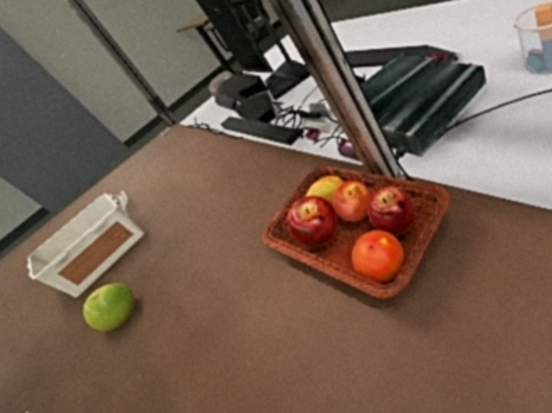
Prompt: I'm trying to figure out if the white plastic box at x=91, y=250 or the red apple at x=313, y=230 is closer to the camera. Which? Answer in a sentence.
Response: In the depth comparison of the white plastic box at x=91, y=250 and the red apple at x=313, y=230, the closer one is the red apple.

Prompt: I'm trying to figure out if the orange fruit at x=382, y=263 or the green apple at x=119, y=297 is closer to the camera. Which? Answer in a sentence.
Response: In the depth comparison of the orange fruit at x=382, y=263 and the green apple at x=119, y=297, the closer one is the orange fruit.

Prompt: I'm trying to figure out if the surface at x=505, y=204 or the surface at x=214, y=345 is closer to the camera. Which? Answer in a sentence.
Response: In the depth comparison of the surface at x=505, y=204 and the surface at x=214, y=345, the closer one is the surface at x=505, y=204.

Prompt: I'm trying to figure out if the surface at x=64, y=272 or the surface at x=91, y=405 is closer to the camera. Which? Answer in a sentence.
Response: In the depth comparison of the surface at x=64, y=272 and the surface at x=91, y=405, the closer one is the surface at x=91, y=405.

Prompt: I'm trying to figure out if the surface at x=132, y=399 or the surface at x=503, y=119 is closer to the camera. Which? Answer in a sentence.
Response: In the depth comparison of the surface at x=132, y=399 and the surface at x=503, y=119, the closer one is the surface at x=503, y=119.

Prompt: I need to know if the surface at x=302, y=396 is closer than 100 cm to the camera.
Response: yes

